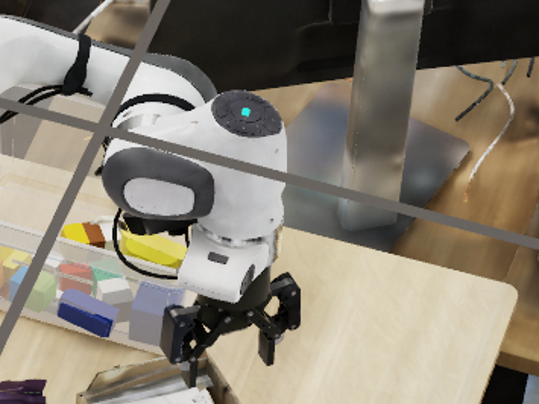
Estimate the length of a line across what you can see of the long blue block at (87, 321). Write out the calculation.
True size ≈ 6.2 cm
Edge pixels: (57, 311), (110, 329)
Apparent size = √((110 - 57)² + (329 - 311)²) = 56 px
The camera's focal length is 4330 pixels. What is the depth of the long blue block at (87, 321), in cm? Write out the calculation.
Distance from the camera = focal length × true size / apparent size = 4330 × 6.2 / 56 = 479.4 cm
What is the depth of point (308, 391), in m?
4.740
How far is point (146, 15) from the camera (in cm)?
535.2
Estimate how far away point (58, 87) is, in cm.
428.9
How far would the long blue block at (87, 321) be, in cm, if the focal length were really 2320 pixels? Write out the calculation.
Distance from the camera = focal length × true size / apparent size = 2320 × 6.2 / 56 = 256.9 cm
